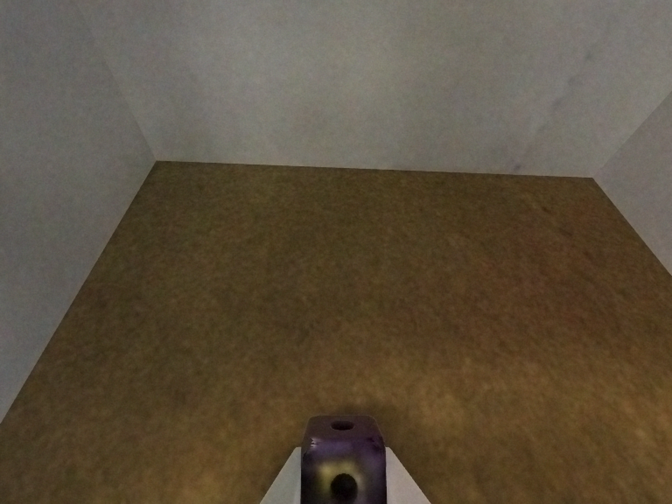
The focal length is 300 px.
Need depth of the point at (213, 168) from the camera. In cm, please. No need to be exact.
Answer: ~31cm
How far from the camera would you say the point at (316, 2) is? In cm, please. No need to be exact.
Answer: ~21cm
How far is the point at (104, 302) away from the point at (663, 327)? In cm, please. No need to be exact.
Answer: ~42cm
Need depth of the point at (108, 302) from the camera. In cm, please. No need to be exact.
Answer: ~22cm
